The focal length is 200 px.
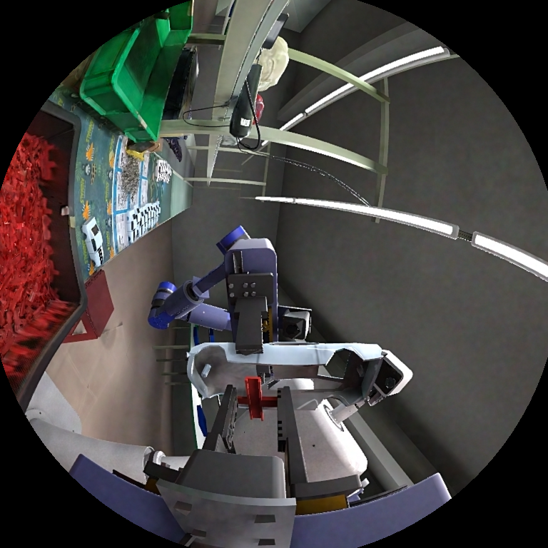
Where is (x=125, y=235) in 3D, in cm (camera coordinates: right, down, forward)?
(-55.4, -14.5, 58.0)

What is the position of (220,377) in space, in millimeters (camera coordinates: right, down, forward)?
(-41, 79, 133)

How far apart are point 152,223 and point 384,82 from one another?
1.476 meters

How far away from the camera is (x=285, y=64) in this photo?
14.11 inches

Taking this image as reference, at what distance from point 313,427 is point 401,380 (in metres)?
0.205

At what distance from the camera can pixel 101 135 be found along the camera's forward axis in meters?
0.279

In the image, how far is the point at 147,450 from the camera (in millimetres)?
326

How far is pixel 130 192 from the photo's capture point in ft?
1.906

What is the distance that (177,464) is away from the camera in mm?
304

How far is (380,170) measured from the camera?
0.732m

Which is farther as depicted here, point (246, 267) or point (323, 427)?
point (323, 427)

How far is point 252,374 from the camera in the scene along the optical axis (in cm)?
13.4

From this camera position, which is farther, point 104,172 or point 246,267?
point 104,172

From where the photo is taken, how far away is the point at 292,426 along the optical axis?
0.252 ft

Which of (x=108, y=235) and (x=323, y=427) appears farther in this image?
(x=108, y=235)

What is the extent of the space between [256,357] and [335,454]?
1.151 feet

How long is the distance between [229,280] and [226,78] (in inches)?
16.20
